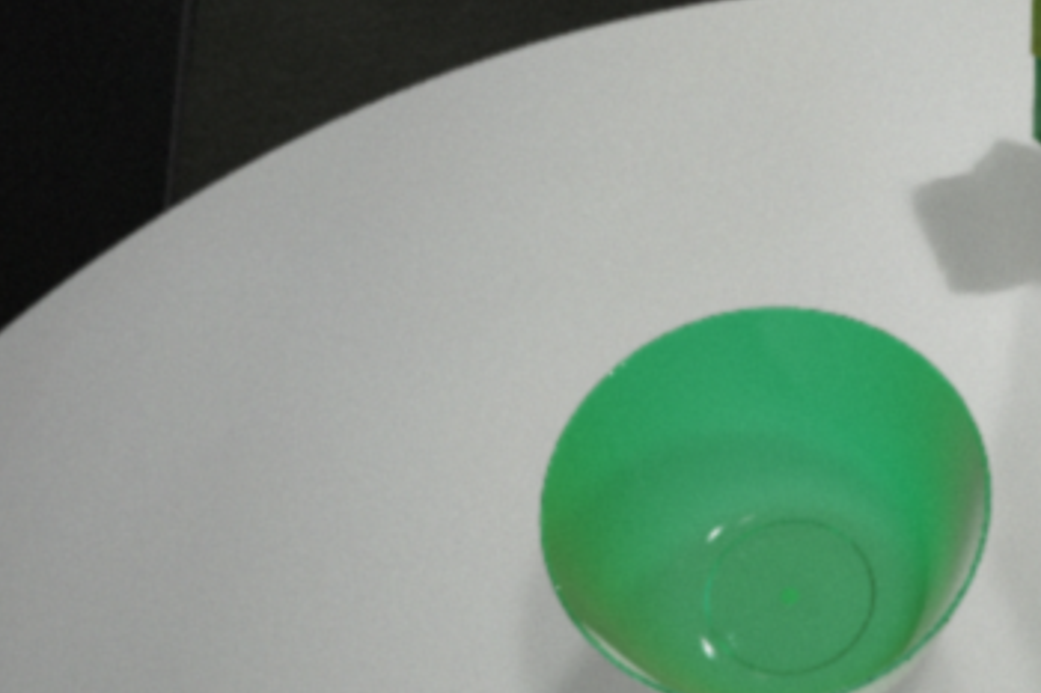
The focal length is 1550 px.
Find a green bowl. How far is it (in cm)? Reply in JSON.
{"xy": [771, 486], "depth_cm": 60.6}
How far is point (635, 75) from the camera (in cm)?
74.5
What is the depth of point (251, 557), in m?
0.63
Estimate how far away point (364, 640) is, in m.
0.60
